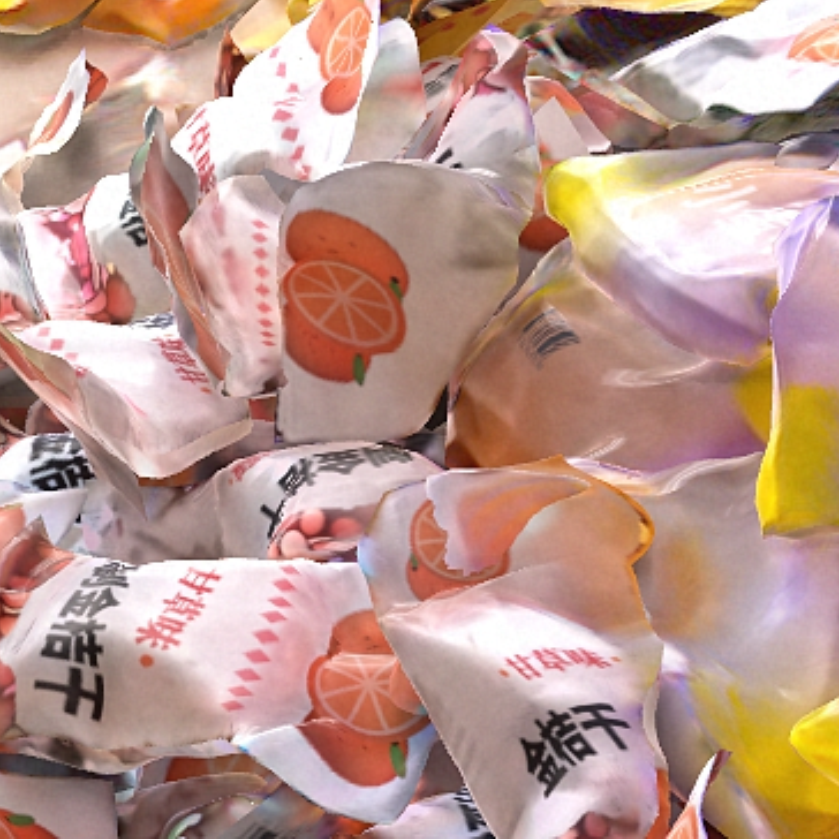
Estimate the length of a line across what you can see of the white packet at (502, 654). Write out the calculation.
Physical size ~ 6.9 cm
Endpoints: (399, 662), (661, 642)
Apparent size = sqrt((661 - 399)**2 + (662 - 642)**2) = 263 px
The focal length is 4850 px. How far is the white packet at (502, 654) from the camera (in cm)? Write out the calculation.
Distance = focal length * physical size / apparent size = 4850 * 6.9 / 263 = 127.2 cm
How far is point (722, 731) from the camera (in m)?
1.206
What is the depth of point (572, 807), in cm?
115.6
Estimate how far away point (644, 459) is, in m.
1.299
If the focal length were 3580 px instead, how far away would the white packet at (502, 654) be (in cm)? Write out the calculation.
Distance = focal length * physical size / apparent size = 3580 * 6.9 / 263 = 93.9 cm
